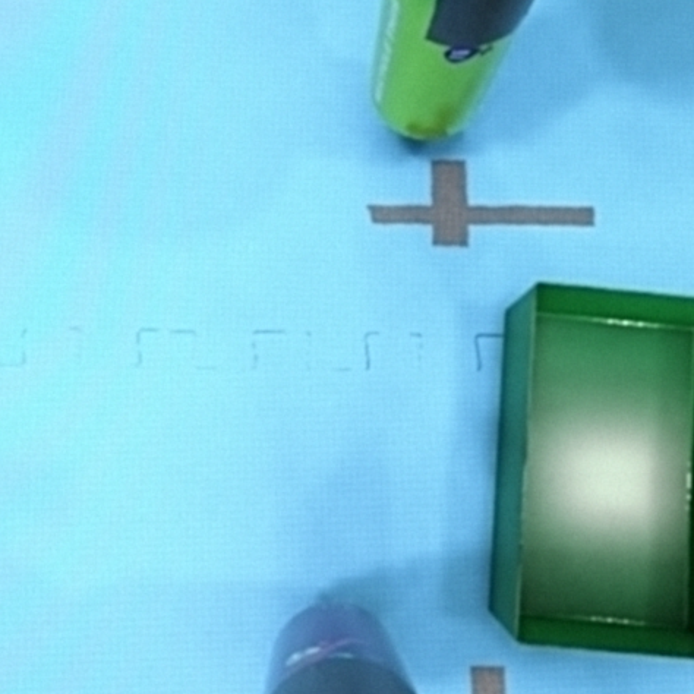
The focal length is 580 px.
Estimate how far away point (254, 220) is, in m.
0.31
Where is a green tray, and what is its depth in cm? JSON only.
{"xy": [678, 463], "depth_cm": 30.0}
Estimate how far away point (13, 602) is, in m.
0.29
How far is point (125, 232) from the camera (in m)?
0.31
